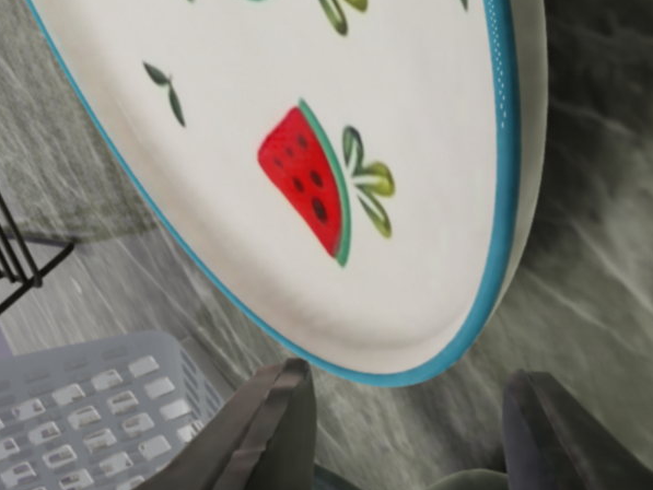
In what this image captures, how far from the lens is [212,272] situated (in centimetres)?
29.4

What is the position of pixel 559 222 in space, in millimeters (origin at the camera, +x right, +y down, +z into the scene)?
(40, -4, 206)

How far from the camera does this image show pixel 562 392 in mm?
133

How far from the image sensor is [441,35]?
0.611 ft

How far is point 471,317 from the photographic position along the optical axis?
18.7cm

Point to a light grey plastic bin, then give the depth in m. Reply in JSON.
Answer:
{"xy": [162, 389], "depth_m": 0.480}

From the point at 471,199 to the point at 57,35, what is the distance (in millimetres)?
159

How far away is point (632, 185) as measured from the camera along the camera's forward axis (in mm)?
184

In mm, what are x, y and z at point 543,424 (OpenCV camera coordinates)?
(22, 18, 122)

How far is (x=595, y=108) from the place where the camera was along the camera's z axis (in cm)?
18.3

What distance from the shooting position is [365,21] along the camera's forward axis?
0.675 feet

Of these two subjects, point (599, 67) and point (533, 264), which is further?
point (533, 264)

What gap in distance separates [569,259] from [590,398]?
1.24 inches

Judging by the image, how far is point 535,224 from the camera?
212 mm

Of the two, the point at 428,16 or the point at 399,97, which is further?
the point at 399,97

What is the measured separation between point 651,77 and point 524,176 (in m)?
0.024

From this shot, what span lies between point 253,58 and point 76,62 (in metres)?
0.082

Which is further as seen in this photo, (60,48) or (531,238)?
(60,48)
